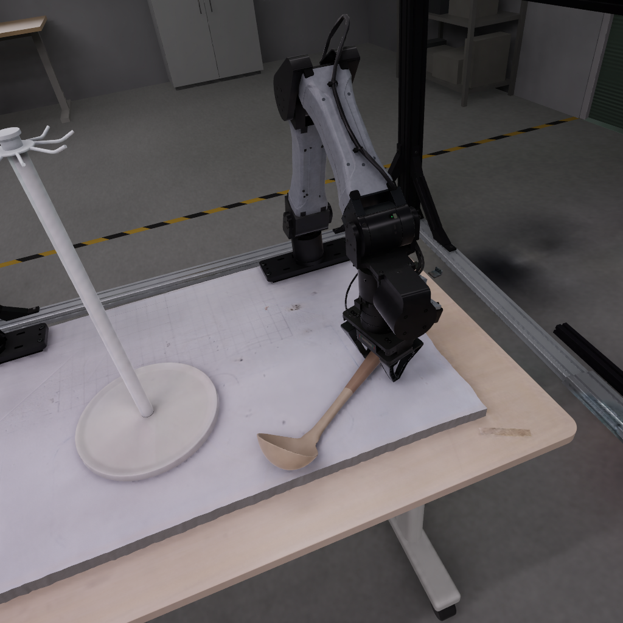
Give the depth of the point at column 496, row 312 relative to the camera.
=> The camera is 178.9 centimeters from the point at column 496, row 312.
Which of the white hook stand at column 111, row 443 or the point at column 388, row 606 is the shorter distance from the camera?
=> Pretty sure it's the white hook stand at column 111, row 443.
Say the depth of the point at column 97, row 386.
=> That's 80.0 centimeters.
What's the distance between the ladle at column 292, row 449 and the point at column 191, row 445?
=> Somewhere around 14.1 centimeters.
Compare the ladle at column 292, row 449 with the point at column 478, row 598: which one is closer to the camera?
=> The ladle at column 292, row 449 is nearer.
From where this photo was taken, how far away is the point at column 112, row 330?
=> Maybe 62.4 centimeters.
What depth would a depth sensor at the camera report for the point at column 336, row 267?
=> Approximately 99.5 centimeters.
